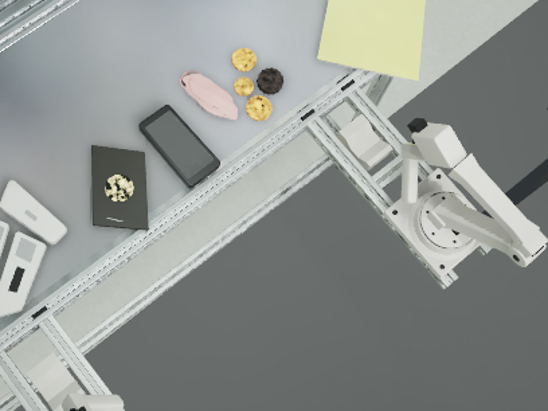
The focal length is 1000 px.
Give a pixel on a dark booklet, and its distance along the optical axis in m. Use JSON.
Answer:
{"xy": [113, 177], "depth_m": 1.827}

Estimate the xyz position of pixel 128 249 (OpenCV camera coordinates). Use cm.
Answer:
(-26.5, 7.9, 181.3)

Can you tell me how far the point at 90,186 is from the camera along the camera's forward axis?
5.993 ft

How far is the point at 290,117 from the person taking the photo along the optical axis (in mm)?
1935

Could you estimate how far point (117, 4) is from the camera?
192.8 centimetres

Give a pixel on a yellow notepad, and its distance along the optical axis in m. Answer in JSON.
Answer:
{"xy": [363, 34], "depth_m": 1.956}

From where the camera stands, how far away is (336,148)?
1912 millimetres

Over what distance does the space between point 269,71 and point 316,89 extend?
98mm

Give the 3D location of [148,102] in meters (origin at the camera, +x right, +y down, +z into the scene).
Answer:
(-0.238, -0.195, 1.881)

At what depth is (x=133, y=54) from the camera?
1904mm

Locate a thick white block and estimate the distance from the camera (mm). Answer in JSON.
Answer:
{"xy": [24, 204], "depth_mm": 1783}

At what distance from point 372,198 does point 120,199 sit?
471mm

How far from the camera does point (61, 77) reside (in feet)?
6.155

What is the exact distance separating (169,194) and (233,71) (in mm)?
274

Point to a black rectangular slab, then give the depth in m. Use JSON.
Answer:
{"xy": [177, 149], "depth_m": 1.838}

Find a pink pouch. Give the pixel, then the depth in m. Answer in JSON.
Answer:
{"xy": [219, 102], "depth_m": 1.878}

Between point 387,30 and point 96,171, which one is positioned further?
point 387,30

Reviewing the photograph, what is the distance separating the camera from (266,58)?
6.337 feet

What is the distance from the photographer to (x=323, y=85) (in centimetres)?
192.9

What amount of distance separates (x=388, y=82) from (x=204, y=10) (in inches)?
17.78

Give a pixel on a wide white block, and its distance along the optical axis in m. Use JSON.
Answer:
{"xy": [28, 255], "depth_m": 1.764}
